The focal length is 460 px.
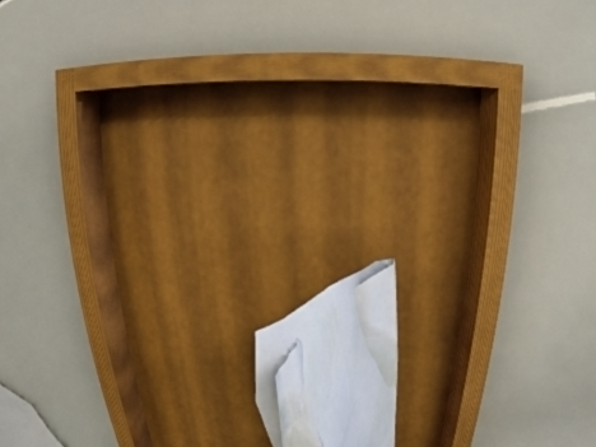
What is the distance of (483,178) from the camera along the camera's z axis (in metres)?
0.141

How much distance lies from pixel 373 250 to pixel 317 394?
0.237 feet

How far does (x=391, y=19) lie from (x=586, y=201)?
103 millimetres

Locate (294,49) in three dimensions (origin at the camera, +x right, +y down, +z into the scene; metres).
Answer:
(-0.002, -0.060, 0.149)

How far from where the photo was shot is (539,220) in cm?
15.9

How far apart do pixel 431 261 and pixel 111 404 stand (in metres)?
0.139

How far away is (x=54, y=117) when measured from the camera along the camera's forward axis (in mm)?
162

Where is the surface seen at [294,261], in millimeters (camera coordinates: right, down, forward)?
(-1, 14, 162)

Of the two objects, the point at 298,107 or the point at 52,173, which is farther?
the point at 52,173

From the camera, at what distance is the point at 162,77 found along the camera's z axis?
0.131 m

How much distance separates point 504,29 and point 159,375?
0.630 feet

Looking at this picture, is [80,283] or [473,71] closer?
[473,71]

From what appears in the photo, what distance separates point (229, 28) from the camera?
0.488 feet

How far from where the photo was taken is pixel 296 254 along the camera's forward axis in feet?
0.529

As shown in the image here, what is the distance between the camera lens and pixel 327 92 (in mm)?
145

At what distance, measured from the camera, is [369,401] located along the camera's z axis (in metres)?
0.128

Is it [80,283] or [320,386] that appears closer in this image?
[320,386]

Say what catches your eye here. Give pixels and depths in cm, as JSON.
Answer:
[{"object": "wooden tray wall", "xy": [466, 400], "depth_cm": 15.5}, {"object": "napkin", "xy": [302, 371], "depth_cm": 9.6}]
